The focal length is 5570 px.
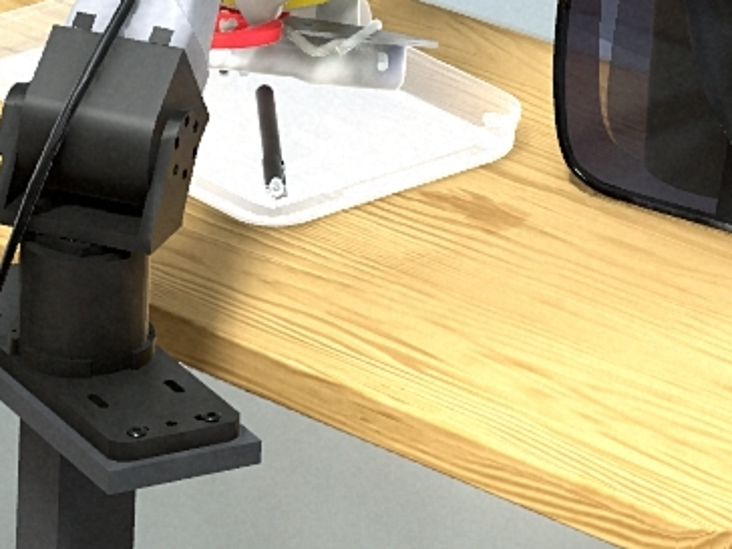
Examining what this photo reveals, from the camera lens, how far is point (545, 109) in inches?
117.97

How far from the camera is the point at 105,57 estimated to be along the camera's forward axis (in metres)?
2.604

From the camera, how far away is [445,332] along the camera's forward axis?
272.9cm

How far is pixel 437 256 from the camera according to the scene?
2.812 metres

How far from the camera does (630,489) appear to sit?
2.582 meters

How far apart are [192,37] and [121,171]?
7.6 cm

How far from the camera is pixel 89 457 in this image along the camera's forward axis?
8.414 ft

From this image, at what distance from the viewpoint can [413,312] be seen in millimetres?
2749

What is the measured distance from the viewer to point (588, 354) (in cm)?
271.4

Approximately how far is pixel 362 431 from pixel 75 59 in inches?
9.05

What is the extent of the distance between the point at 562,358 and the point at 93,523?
9.57 inches

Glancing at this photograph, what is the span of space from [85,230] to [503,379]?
0.227 metres

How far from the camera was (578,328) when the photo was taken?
107.94 inches

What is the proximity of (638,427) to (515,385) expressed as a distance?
70 millimetres

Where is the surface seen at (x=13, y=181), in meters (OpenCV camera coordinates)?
(-0.165, -0.043, 2.614)

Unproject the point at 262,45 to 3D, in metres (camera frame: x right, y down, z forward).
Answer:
(-0.055, -0.122, 2.960)

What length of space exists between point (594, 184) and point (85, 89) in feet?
1.270

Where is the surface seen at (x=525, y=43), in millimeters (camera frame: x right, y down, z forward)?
(88, -128, 3082)
